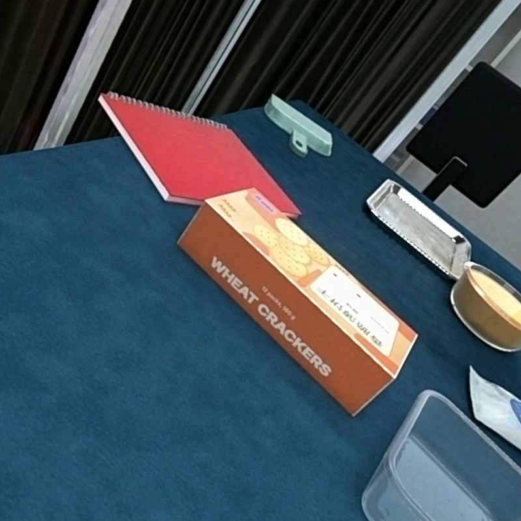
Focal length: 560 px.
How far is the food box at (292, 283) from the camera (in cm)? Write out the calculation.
Actual size ≈ 19.8 cm
Edges: (206, 199), (391, 381)
Size in pixels = √((391 − 206)² + (381 − 199)²) = 260 px
Distance = focal length × actual size / size in pixels = 560 × 19.8 / 260 = 42.6 cm
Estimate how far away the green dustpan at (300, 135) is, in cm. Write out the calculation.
Actual size ≈ 13.4 cm
Edges: (264, 110), (329, 155)
Size in pixels = √((329 − 264)² + (155 − 110)²) = 79 px
Distance = focal length × actual size / size in pixels = 560 × 13.4 / 79 = 95.0 cm
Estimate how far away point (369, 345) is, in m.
0.422
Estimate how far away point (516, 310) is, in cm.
71.8
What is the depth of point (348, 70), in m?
1.216
